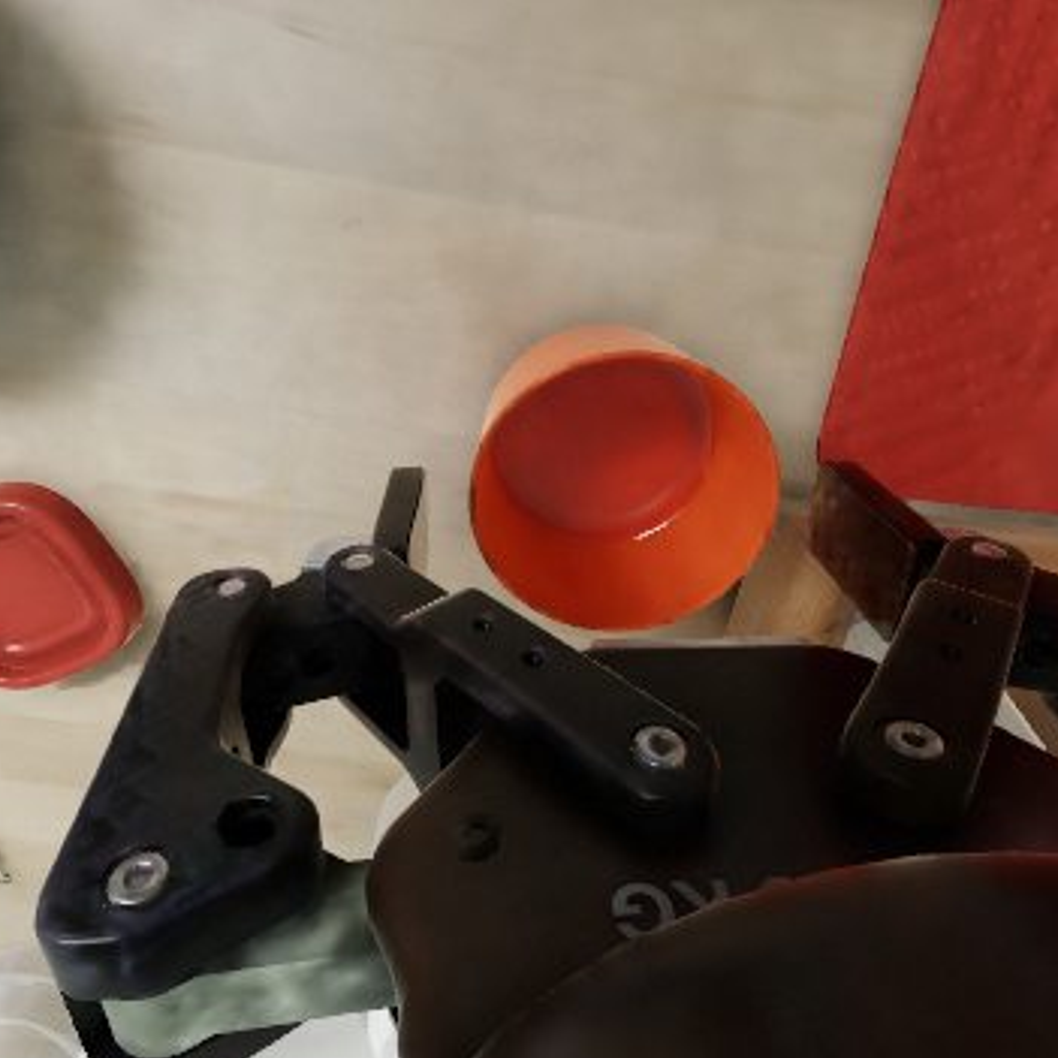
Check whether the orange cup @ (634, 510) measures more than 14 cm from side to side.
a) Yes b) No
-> b
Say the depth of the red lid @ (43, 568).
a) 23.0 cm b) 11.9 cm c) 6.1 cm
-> a
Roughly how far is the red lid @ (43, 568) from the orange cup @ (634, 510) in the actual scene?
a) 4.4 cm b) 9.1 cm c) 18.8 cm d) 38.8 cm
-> c
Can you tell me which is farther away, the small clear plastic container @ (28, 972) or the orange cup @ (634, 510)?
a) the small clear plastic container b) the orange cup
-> a
